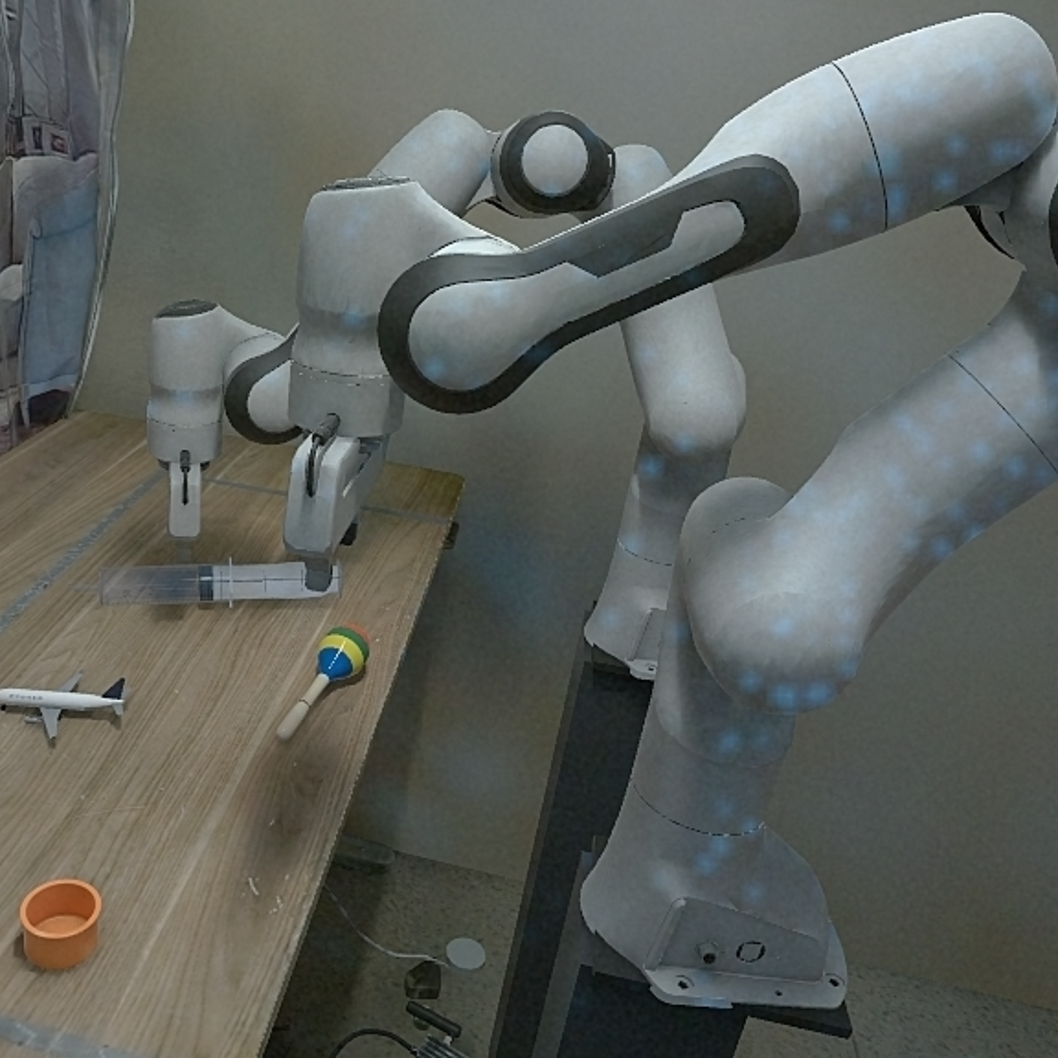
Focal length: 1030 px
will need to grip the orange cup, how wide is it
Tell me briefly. The orange cup: about 5.5 cm.
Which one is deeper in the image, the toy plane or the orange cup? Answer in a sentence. The toy plane sits farther back.
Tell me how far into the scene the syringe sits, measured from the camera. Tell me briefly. Estimated at 127.6 cm.
